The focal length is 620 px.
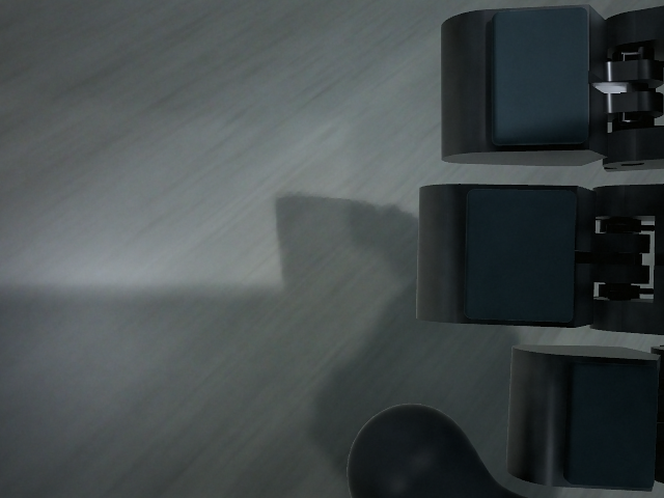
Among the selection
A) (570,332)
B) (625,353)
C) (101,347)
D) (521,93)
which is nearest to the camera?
(521,93)

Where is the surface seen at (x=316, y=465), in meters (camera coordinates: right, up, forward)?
(-0.004, -0.056, 0.161)

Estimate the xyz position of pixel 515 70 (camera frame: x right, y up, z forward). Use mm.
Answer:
(30, 30, 102)

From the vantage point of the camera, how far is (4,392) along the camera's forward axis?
0.135 metres

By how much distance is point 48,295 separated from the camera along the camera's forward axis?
14.4 cm

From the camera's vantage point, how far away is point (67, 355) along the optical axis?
14.2 centimetres

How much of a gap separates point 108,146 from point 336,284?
0.234 feet

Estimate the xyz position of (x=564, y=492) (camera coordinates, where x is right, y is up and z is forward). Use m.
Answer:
(0.073, -0.076, 0.193)

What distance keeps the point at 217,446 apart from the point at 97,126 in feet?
0.283

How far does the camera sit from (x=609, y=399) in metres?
0.112

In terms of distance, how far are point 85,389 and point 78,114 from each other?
68mm

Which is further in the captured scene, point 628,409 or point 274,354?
point 274,354

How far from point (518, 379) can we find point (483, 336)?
0.077m

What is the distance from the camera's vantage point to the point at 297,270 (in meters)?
0.173

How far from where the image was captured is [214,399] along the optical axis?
154 millimetres

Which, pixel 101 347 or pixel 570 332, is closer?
pixel 101 347

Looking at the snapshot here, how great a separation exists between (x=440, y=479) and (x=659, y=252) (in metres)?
0.055

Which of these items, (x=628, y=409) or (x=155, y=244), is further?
(x=155, y=244)

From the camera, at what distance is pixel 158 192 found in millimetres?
161

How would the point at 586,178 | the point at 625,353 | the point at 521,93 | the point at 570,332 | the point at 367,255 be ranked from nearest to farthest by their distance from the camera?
the point at 521,93
the point at 625,353
the point at 367,255
the point at 570,332
the point at 586,178

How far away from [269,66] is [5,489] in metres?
0.129

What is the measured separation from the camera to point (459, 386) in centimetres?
18.6

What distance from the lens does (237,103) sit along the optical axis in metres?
0.178
